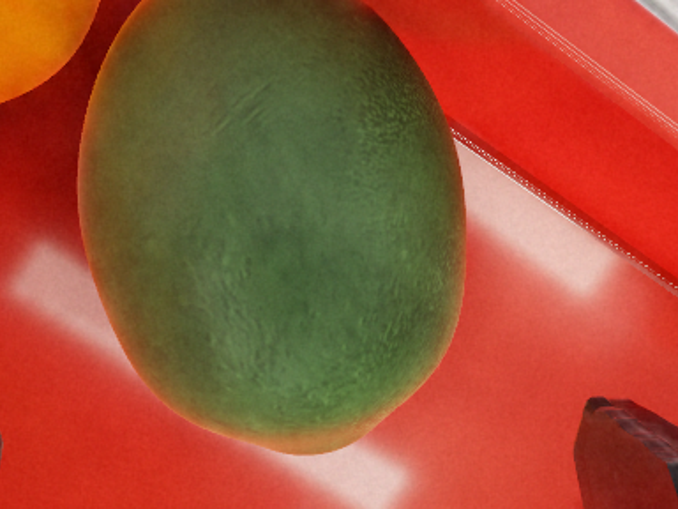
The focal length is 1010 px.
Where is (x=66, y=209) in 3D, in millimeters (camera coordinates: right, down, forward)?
(-56, -9, 207)

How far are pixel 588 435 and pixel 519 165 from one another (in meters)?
0.09

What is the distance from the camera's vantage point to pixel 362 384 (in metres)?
0.16

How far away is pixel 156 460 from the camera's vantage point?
219 mm

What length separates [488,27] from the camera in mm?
151

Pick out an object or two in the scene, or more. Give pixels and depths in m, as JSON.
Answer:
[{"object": "dark green fruit", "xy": [276, 248], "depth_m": 0.149}]

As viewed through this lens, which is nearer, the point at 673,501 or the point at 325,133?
the point at 673,501

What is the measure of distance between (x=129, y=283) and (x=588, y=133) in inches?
3.16

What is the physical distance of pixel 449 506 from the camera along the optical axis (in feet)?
0.77

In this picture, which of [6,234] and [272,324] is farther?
[6,234]

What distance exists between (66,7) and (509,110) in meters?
0.08

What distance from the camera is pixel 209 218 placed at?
148 millimetres

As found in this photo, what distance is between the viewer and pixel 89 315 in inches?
8.32

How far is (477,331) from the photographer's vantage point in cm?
23.0

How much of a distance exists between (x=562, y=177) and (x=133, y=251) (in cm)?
9.6

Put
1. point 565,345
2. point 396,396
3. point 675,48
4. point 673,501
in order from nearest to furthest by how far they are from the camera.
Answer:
point 673,501, point 675,48, point 396,396, point 565,345

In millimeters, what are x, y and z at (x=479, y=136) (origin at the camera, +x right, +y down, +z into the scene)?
(30, -26, 219)

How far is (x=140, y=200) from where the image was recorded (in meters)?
0.15
